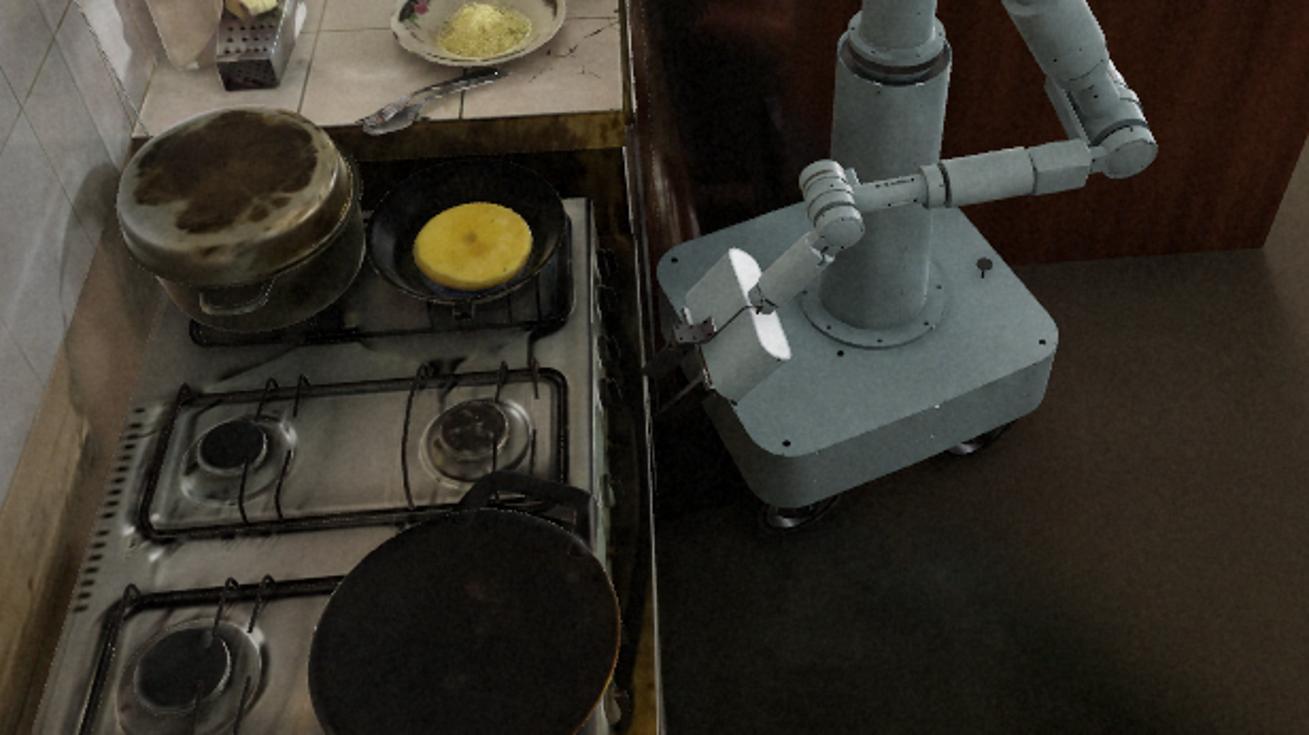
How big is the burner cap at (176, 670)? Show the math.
Actual span ≈ 8.1 cm
Opposite edges: (136, 670), (225, 670)
Span in the image = 225 - 136 = 89 px
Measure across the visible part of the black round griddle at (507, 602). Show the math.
Actual span ≈ 27.4 cm
Opposite edges: (327, 602), (617, 602)
Span in the image = 617 - 327 = 290 px
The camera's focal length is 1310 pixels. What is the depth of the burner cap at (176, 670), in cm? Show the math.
Distance from the camera = focal length × actual span / span in the image = 1310 × 8.1 / 89 = 119.2 cm
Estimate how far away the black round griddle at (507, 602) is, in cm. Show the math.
Distance from the camera = focal length × actual span / span in the image = 1310 × 27.4 / 290 = 123.8 cm
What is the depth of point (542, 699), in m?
1.176
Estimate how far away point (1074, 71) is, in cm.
137.6
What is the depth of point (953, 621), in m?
2.167
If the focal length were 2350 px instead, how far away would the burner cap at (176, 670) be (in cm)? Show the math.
Distance from the camera = focal length × actual span / span in the image = 2350 × 8.1 / 89 = 213.9 cm
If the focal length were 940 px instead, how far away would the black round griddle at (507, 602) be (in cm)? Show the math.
Distance from the camera = focal length × actual span / span in the image = 940 × 27.4 / 290 = 88.8 cm
